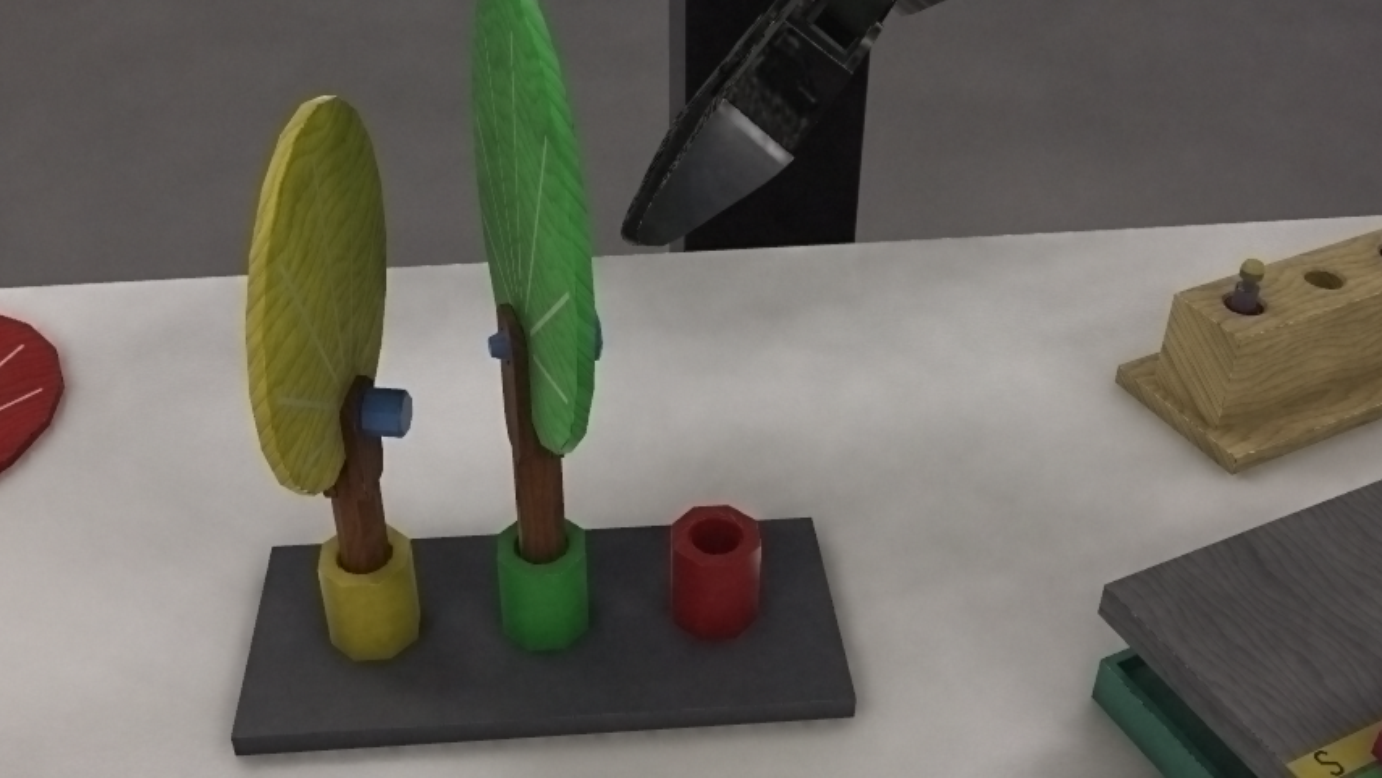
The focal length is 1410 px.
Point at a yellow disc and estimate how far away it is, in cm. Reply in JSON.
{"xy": [341, 217], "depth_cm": 45.2}
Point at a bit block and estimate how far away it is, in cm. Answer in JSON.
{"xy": [1319, 325], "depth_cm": 62.1}
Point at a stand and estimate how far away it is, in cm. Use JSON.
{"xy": [731, 589], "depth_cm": 51.3}
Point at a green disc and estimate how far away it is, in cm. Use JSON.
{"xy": [514, 125], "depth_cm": 42.4}
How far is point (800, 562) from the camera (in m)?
0.561
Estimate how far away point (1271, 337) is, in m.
0.609
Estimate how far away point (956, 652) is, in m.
0.535
